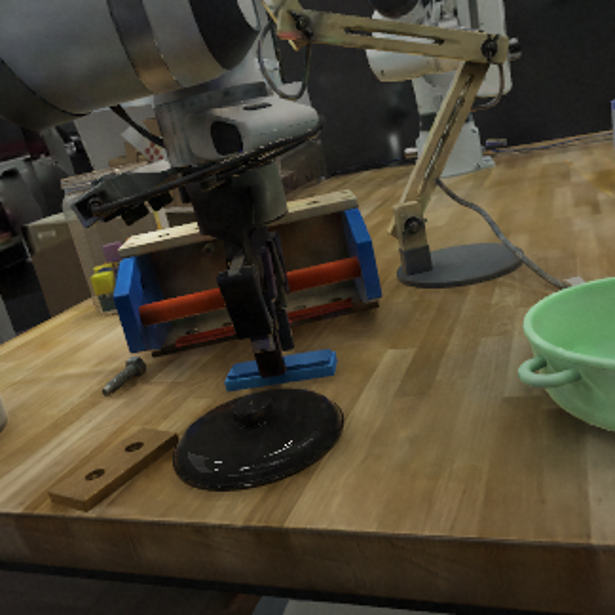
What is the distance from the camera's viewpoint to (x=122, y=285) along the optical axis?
0.62 m

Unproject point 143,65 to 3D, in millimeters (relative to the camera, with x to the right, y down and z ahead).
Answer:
(-96, -141, 384)

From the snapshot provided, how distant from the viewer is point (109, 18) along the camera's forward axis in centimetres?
36.6

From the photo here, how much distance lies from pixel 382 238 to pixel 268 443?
2.038ft

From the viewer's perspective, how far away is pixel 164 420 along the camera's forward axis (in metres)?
0.54

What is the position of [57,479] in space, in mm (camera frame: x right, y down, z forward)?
(-182, 126, 485)

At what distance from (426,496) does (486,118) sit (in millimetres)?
2105

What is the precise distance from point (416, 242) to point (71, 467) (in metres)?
0.44

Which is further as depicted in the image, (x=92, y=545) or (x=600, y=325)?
(x=600, y=325)

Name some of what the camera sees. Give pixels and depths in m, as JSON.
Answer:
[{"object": "lamp", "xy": [448, 44], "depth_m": 0.693}, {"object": "light green bowl", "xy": [579, 346], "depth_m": 0.473}, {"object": "small wooden plate", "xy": [86, 498], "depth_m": 0.431}, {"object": "black pot lid", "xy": [221, 441], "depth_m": 0.448}, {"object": "blue block", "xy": [310, 359], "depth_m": 0.561}]

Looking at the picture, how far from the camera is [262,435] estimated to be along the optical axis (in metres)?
0.44

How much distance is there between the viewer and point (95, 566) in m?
0.44

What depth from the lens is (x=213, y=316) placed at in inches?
29.69

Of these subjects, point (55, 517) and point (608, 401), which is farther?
point (55, 517)

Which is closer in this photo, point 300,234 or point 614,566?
point 614,566

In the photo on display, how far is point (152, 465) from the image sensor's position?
0.47 meters

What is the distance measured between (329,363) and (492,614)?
23.4cm

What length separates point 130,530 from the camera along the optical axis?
0.41 meters
